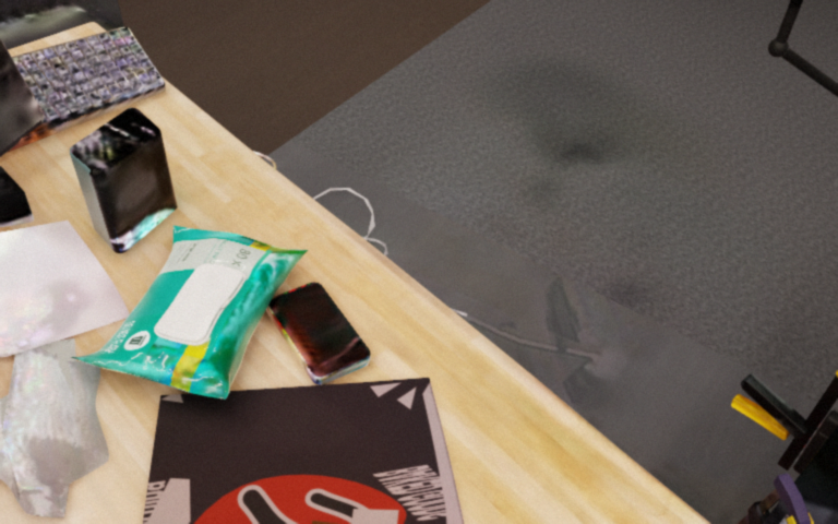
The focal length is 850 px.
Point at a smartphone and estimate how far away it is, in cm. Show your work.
Pixel: (313, 348)
Edge pixels: (291, 350), (344, 315)
Span in the image = √((344 - 291)² + (350 - 315)²) = 64 px
Physical span ≈ 7.5 cm
Distance = focal length × physical span / span in the image = 850 × 7.5 / 64 = 99.6 cm
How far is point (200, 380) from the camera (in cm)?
86.9
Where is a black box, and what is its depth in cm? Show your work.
Pixel: (143, 186)
Edge pixels: (108, 121), (145, 234)
Span in the image = √((145 - 108)² + (234 - 121)²) = 119 px
Physical span ≈ 14.7 cm
Distance = focal length × physical span / span in the image = 850 × 14.7 / 119 = 105.0 cm
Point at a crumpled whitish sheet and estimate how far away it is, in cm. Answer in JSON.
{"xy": [46, 379], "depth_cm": 92.0}
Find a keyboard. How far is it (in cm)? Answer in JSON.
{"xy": [124, 74], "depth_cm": 132.2}
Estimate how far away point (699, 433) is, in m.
2.086
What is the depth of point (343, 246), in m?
1.100
